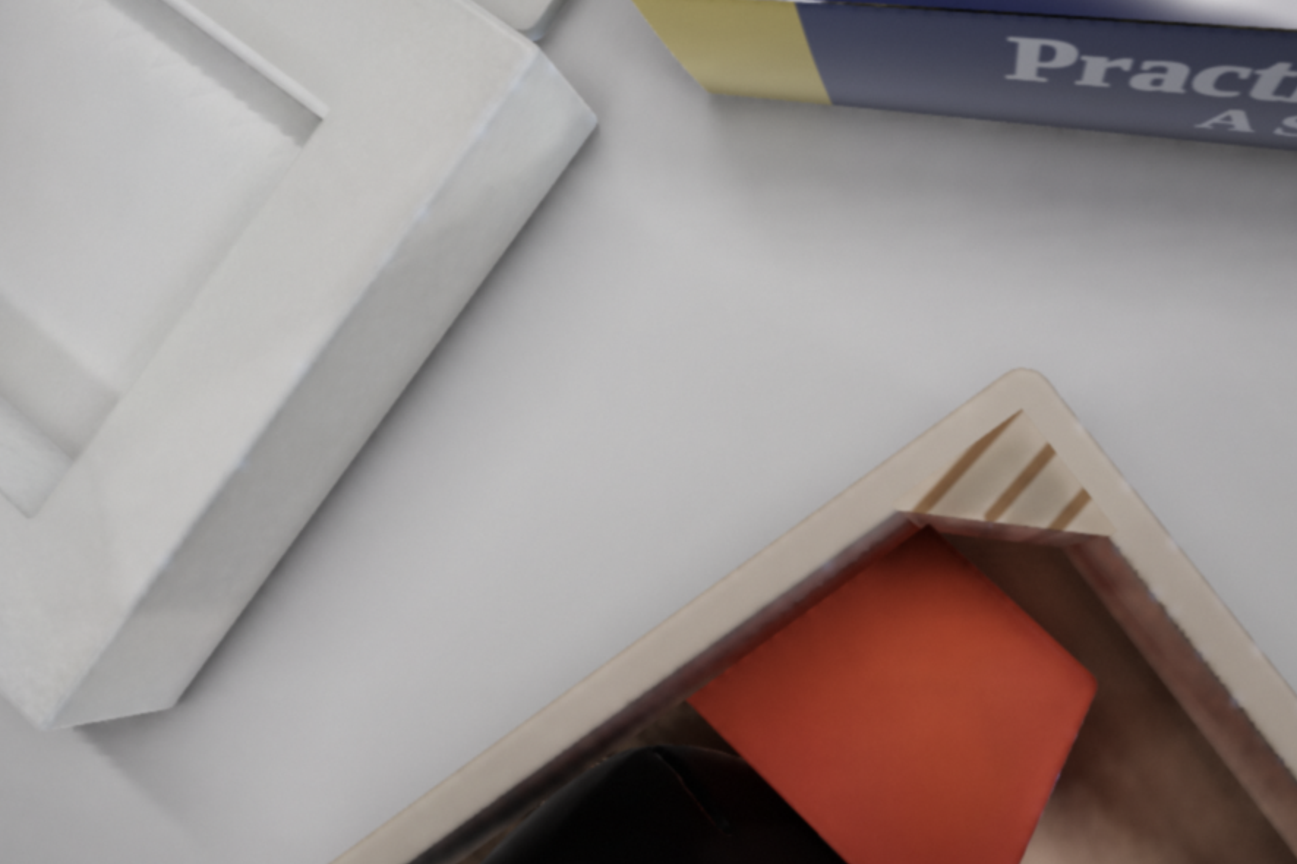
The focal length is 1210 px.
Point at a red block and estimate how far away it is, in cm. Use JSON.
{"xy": [928, 652], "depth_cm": 13.1}
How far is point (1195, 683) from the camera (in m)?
0.126
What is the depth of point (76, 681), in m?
0.165
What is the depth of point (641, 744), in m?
0.175
